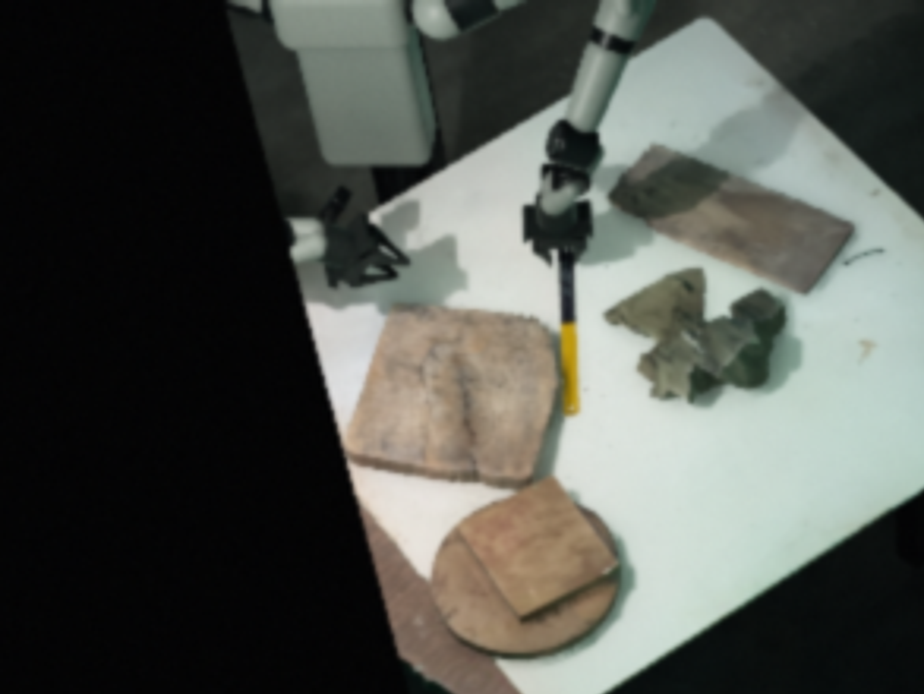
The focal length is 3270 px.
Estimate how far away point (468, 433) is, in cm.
467.5
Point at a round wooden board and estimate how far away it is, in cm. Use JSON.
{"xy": [493, 632], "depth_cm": 447.9}
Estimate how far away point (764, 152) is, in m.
4.99
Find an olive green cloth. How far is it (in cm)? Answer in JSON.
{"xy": [692, 348], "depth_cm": 467.2}
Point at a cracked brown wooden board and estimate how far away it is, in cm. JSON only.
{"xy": [427, 414], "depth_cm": 470.2}
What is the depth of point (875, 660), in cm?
525.4
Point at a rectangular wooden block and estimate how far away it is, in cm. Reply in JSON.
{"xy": [556, 559], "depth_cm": 452.0}
